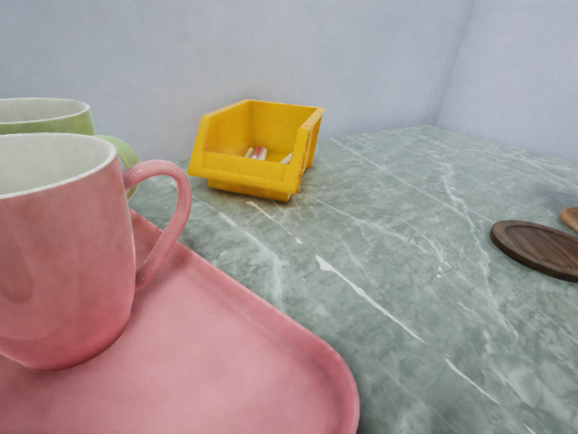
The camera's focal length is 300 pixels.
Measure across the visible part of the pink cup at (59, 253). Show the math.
Physical size ≈ 12.2 cm
Edges: (59, 133), (59, 370)
Size in the image = 370 - 133 = 237 px
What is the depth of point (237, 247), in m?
0.26
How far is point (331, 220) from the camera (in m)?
0.31
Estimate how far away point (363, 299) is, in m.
0.21
